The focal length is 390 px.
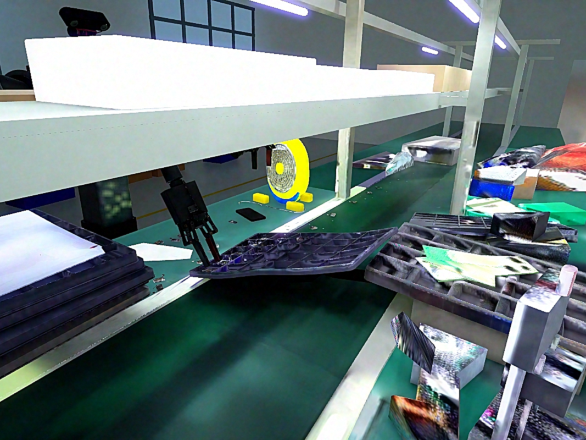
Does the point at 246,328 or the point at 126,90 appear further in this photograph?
the point at 246,328

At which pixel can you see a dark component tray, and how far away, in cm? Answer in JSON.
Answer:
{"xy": [325, 251], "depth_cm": 110.4}

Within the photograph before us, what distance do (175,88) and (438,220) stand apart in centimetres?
125.7

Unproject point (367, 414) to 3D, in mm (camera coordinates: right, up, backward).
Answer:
(137, -359, -709)

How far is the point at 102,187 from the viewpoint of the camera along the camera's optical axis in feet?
4.77

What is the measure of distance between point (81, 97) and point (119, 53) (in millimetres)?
93

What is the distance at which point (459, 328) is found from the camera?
88.2 cm

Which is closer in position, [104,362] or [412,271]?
[104,362]

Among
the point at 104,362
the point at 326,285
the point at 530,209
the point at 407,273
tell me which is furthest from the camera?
the point at 530,209

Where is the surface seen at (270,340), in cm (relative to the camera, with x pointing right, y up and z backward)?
(-5.3, -28.2, -90.5)

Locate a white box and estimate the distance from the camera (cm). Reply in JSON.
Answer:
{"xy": [85, 60], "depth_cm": 44.5}

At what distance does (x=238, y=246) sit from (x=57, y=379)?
61.4cm

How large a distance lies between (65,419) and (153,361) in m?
0.18

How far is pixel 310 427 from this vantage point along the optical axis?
2.233ft

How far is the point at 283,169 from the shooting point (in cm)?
180.5

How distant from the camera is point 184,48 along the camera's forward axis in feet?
1.60

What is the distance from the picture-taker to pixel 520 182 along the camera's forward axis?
1.81 meters

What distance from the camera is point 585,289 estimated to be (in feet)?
3.08

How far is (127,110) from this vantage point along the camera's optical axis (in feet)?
1.40
